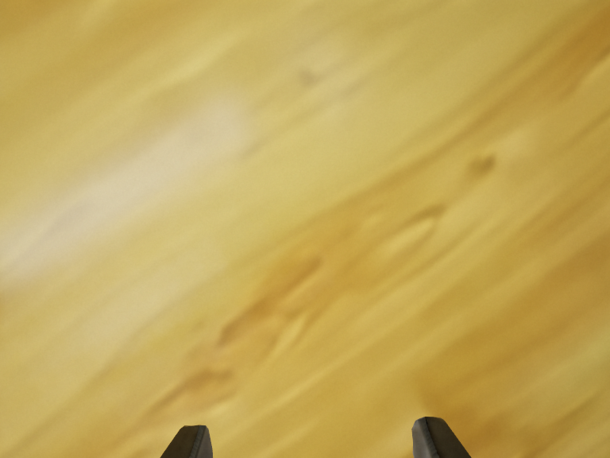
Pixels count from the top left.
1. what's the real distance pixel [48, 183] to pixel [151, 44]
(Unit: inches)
About 2.7 in.
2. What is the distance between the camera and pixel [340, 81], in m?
About 0.213 m.
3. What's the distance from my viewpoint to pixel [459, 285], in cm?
About 21.5 cm.
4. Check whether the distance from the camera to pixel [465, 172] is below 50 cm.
Yes.
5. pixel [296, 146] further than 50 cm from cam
No.
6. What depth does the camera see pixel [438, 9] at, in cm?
About 21.3 cm.
